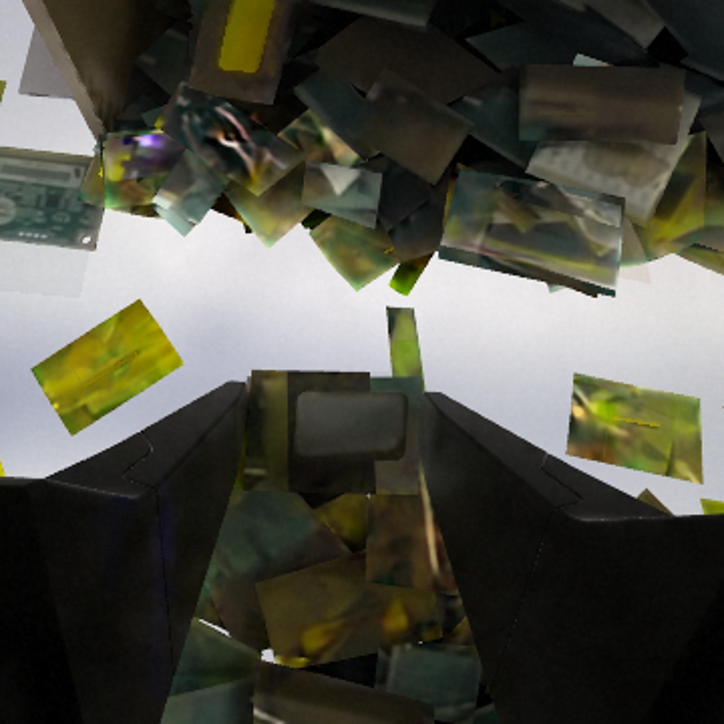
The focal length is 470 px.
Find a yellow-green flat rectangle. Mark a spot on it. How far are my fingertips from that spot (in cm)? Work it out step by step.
Where the fingertips would meet: at (325, 407), depth ≈ 11.2 cm
Yellow-green flat rectangle: at (113, 363), depth ≈ 15.3 cm
Forward = object depth - fingertip depth = 15.3 - 11.2 = 4.1 cm
Right of the fingertips ≈ -6.7 cm
Down from the fingertips ≈ -1.0 cm
Straight-line distance = √(forward² + right² + down²) = √(4.1² + (-6.7)² + (-1.0)²) = 7.9 cm
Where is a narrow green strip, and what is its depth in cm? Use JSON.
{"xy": [407, 332], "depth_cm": 15.7}
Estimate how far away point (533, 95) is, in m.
0.13
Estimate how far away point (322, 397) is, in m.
0.11
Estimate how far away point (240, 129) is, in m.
0.14
